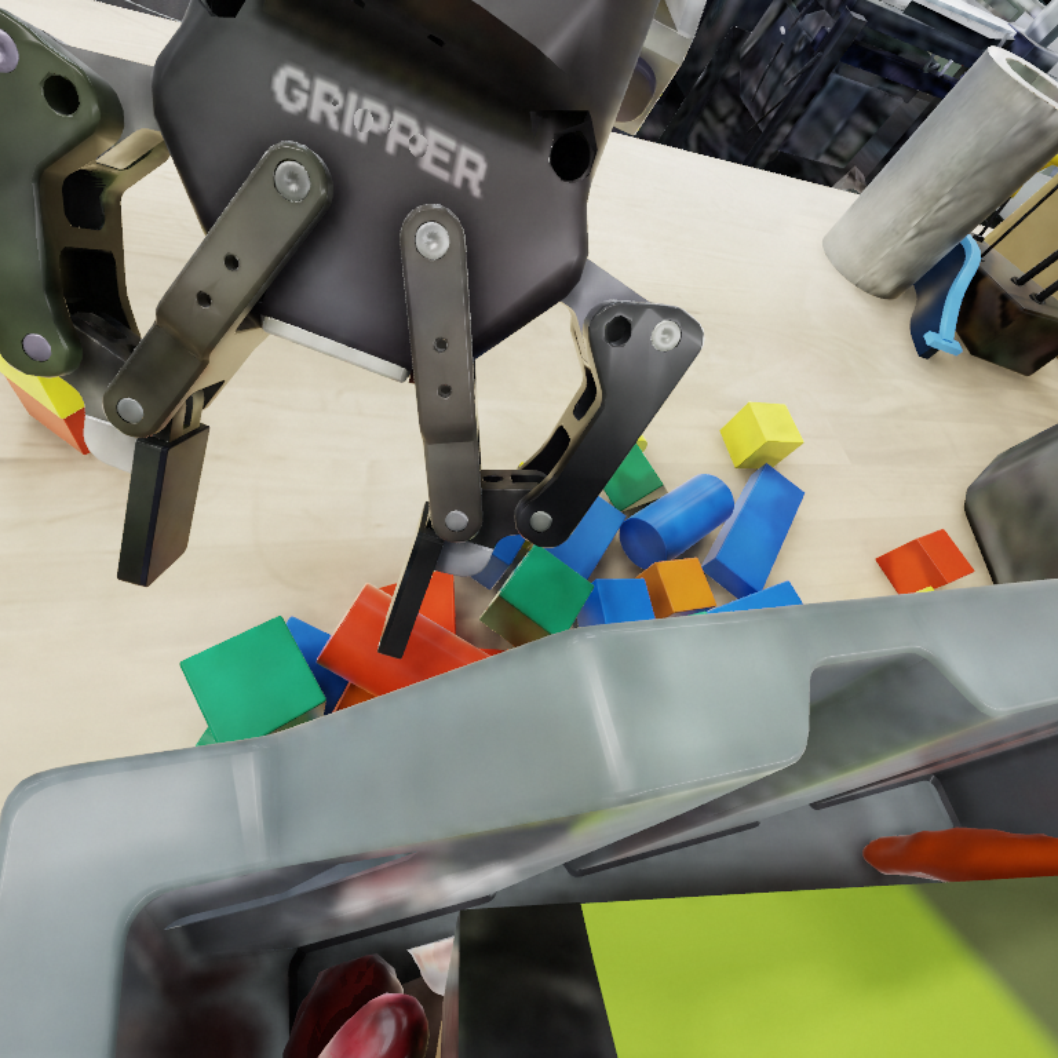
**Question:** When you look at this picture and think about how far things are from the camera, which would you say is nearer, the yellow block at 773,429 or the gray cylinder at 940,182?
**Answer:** the yellow block

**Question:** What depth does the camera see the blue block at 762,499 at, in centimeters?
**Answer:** about 32.2cm

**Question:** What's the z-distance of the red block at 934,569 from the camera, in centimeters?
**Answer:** about 32.1cm

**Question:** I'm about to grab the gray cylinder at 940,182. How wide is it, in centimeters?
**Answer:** about 9.1cm

